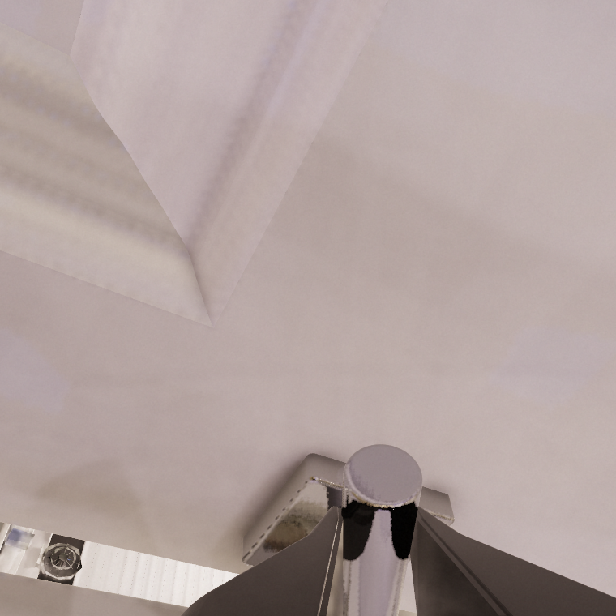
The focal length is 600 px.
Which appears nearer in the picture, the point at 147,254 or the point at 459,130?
the point at 459,130

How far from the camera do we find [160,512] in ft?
0.774

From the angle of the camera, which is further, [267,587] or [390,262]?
[390,262]

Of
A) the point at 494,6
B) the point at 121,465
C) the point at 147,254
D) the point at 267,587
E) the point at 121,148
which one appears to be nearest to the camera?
the point at 267,587

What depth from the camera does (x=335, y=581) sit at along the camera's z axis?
0.105 meters

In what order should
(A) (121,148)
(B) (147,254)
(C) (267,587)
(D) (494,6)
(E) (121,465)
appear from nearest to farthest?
(C) (267,587) → (D) (494,6) → (A) (121,148) → (B) (147,254) → (E) (121,465)

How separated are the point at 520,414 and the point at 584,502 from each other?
67mm

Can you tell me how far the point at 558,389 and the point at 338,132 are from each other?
0.387 feet

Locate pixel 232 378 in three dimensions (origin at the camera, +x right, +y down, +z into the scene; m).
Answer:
(-0.024, 0.023, 0.193)

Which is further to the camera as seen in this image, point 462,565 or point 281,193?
point 281,193

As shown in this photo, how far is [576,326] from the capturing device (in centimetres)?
18.4

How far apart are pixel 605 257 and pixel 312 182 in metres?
0.087

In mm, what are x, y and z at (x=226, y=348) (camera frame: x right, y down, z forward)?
(-25, 13, 186)

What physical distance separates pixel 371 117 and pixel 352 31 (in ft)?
0.063

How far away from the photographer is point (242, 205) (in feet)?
0.530

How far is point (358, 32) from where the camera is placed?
0.133m

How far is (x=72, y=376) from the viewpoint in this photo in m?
0.191

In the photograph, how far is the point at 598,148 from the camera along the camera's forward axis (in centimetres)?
14.9

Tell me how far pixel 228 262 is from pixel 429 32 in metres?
0.077

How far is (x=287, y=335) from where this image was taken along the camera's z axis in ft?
0.601

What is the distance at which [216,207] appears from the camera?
0.548ft

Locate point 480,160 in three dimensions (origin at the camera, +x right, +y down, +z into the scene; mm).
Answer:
(43, -37, 151)

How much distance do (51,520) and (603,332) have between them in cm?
21.4
